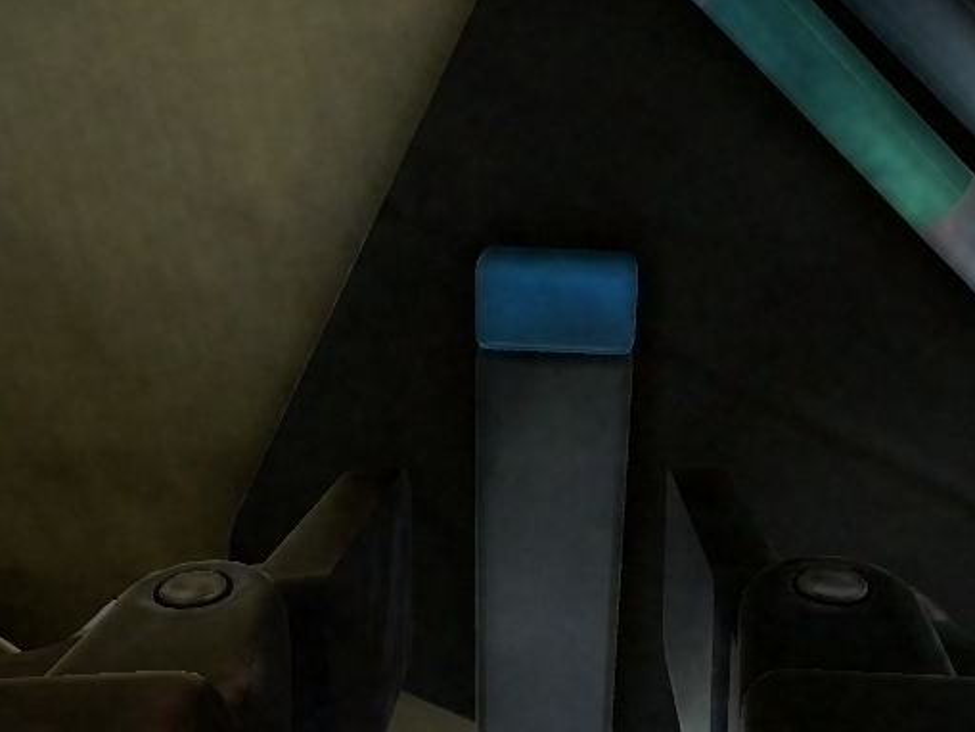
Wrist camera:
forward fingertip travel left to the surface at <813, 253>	0.5 cm
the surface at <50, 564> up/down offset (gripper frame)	1.4 cm down
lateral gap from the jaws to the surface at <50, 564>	7.4 cm to the left
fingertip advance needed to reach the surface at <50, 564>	3.3 cm
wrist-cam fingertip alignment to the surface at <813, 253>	3.2 cm to the right; 3.3 cm up
